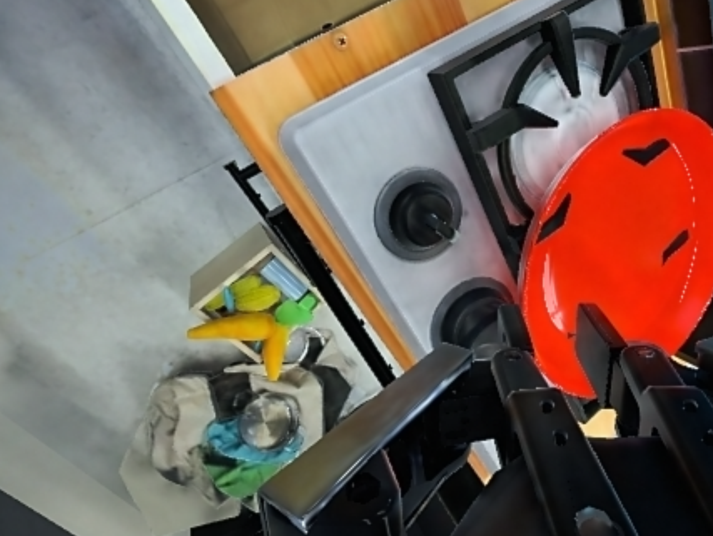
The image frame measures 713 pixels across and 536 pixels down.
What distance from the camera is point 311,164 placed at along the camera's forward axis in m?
0.21

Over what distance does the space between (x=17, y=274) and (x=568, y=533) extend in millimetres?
821

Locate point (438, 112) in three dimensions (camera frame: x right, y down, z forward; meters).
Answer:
(0.044, -0.078, 0.212)

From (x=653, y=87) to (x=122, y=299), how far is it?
0.77 m

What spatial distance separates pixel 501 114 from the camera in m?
0.20

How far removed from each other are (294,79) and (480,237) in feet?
0.41

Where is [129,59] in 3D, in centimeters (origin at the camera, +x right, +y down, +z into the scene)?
(-28.9, -28.8, 68.2)

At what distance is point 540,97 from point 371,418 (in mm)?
199

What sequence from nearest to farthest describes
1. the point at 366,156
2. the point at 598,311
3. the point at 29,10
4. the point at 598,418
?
the point at 598,311 < the point at 366,156 < the point at 598,418 < the point at 29,10

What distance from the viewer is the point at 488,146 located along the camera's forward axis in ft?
0.67

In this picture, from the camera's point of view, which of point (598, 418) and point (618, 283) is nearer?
point (618, 283)

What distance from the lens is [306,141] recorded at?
0.20 meters

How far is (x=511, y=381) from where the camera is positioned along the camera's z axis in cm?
10.2

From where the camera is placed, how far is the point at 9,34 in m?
0.65

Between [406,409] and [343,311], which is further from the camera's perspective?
[343,311]

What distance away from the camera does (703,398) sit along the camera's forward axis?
7.9cm

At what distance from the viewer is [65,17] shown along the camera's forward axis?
65.4 cm

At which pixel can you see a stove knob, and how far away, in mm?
(408, 216), 210 mm
